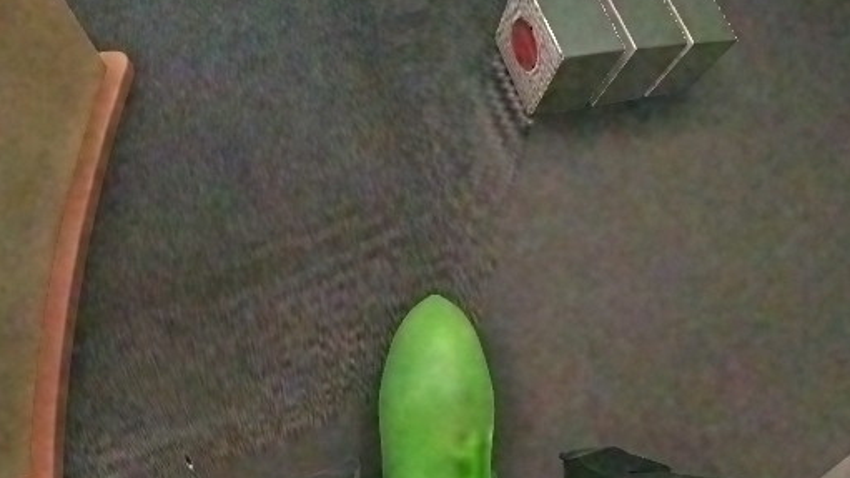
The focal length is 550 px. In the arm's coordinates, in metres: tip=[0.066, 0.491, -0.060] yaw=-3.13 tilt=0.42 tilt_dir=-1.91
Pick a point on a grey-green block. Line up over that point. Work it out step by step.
Grey-green block: pixel (702, 37)
Where the gripper would land: (450, 465)
Offset right in the image: about 0.079 m
Offset up in the image: about 0.131 m
Image right, in the arm's axes = (cos(yaw), sin(yaw)) = (cos(-3.13), sin(-3.13)) = (-1.000, -0.012)
Image up, in the arm's axes = (-sin(yaw), cos(yaw)) = (0.012, -1.000)
Move = offset right * image right + offset up * image up = 0.079 * (-1.000, -0.012) + 0.131 * (0.012, -1.000) = (-0.077, -0.132) m
Goal = tip + move = (0.066, 0.491) + (-0.077, -0.132) = (-0.011, 0.359) m
Distance to move = sqrt((-0.077)^2 + (-0.132)^2) = 0.153 m
Lined up already (within 0.02 m)? 0.153 >= 0.02, so no
